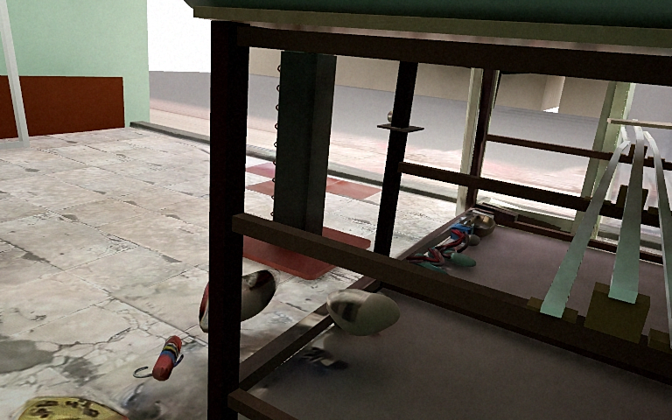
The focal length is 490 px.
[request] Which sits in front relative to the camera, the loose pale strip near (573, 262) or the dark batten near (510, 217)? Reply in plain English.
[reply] The loose pale strip is in front.
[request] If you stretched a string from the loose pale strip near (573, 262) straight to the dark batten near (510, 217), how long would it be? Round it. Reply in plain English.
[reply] Roughly 164cm in a straight line.
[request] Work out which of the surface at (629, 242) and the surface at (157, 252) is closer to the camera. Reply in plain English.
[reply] the surface at (629, 242)
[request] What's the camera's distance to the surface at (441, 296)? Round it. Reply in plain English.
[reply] Around 71cm.
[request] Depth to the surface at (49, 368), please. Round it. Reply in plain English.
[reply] The camera is 118cm from the surface at (49, 368).
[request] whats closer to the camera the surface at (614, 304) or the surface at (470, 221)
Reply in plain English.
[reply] Going with the surface at (614, 304).
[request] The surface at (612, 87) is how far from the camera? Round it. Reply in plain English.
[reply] The surface at (612, 87) sits about 207cm away.
